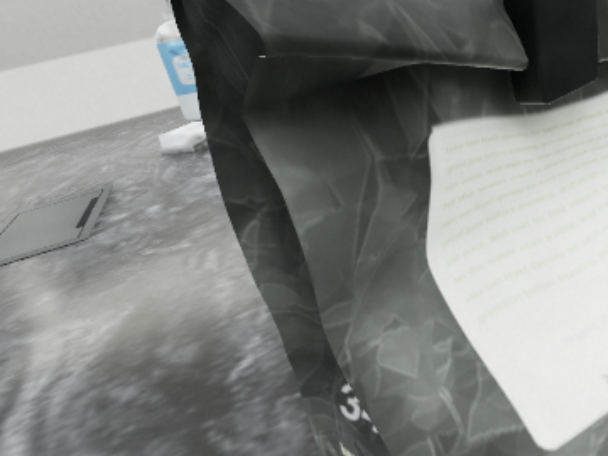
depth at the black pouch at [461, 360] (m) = 0.10
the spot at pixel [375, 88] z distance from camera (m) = 0.09
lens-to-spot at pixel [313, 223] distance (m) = 0.09
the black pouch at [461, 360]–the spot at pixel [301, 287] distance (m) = 0.04
